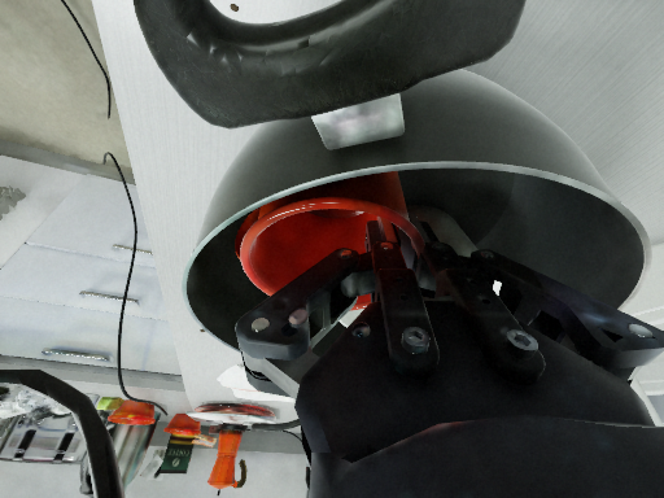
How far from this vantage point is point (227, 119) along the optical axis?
0.079 m

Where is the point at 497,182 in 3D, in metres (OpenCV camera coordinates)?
(0.124, -0.050, 0.215)

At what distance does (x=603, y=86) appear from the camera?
0.536ft

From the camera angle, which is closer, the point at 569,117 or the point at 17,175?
the point at 569,117

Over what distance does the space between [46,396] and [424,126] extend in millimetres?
130

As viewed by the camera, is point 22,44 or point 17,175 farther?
point 17,175

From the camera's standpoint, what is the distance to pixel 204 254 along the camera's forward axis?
6.96 inches

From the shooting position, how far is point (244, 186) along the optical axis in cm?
11.3

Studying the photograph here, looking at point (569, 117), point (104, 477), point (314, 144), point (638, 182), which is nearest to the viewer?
point (104, 477)

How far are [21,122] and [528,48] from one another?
5.907 ft

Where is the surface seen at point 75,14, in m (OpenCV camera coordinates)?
(-0.810, -0.741, 0.905)

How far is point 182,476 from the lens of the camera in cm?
129.7

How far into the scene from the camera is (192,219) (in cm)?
26.2

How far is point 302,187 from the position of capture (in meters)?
0.092

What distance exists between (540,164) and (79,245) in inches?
53.56

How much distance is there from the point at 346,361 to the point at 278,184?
0.199 ft

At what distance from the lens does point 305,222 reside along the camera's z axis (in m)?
0.206

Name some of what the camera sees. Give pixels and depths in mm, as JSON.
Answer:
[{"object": "red bowl", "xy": [125, 414], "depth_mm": 921}, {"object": "orange coffee pot", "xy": [217, 479], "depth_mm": 1133}]
